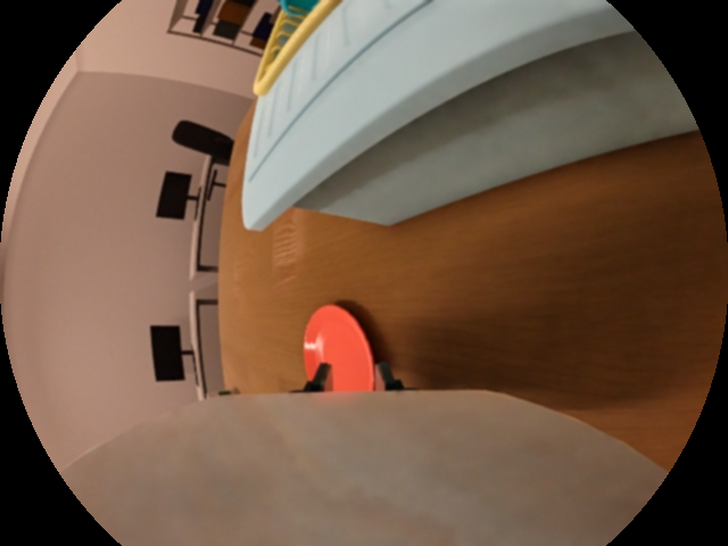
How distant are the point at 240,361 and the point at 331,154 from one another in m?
0.53

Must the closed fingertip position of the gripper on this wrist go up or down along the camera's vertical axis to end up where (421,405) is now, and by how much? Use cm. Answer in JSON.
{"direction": "up", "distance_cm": 3.6}

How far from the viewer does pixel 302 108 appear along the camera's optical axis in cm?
6.3

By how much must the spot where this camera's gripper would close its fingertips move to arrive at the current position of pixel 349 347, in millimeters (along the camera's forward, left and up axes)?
(54, 6, 9)

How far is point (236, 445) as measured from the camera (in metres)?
0.03

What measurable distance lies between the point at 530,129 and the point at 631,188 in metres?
0.06

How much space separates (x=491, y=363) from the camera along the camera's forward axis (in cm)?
11.5

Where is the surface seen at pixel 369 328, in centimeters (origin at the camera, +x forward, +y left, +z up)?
(18.6, -0.4, -4.1)

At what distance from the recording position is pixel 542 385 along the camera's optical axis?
0.09m

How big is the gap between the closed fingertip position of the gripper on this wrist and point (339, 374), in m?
0.07

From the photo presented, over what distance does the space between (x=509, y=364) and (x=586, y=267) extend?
2.41 inches

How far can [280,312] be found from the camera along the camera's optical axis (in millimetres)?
308

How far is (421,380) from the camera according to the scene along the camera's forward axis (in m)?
0.15

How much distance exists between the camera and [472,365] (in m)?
0.12

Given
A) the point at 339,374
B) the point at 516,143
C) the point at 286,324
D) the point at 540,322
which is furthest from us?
the point at 286,324

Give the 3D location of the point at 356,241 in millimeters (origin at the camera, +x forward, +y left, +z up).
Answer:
(201, 6, 25)

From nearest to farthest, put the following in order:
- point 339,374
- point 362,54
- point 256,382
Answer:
point 362,54
point 339,374
point 256,382

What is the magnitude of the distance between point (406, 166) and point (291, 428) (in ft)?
0.31

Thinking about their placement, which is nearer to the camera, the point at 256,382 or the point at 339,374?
the point at 339,374

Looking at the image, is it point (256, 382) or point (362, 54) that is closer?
point (362, 54)

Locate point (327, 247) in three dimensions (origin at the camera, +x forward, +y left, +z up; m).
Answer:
(0.233, 0.035, 0.024)

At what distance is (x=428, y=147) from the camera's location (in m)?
0.08

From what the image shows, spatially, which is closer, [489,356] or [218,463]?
[218,463]

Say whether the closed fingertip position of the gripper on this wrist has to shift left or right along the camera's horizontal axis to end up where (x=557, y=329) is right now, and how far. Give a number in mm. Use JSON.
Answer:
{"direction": "right", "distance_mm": 96}

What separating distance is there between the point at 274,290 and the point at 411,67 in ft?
1.05

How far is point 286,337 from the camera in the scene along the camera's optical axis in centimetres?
29.4

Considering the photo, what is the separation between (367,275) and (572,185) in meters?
0.15
